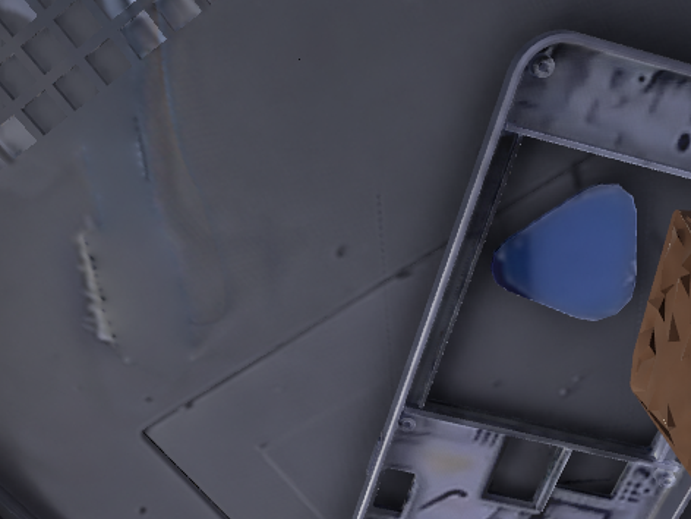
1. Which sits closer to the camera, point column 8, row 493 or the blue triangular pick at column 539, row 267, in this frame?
blue triangular pick at column 539, row 267
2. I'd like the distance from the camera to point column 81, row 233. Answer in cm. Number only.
14.1
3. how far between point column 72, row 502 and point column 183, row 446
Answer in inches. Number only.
1.3
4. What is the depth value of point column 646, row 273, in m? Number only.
0.143
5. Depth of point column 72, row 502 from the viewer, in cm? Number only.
16.9
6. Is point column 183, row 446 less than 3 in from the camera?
No.
